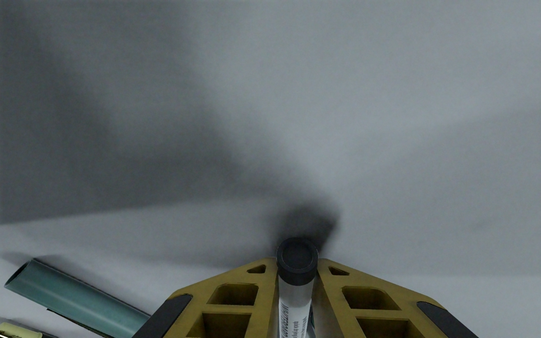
what is distance of the white marker located at <289, 254> to the camera
Answer in centimetres. Round it. Write numbers in words. Eight centimetres.
distance from camera to the spot at <283, 179>? Answer in centimetres. Round it. Write numbers in words. Seven centimetres.
The spot at <419, 294> vs the teal fountain pen cap located at <75, 305>, which is nearer the lens? The spot at <419, 294>.
Depth of the spot at <58, 295> from the viewer? Answer in centimetres. Round it. Write numbers in words. Ten centimetres.
What distance separates the spot at <500, 224> from the camera? Answer in centimetres. Round it. Write numbers in words. Seven centimetres.
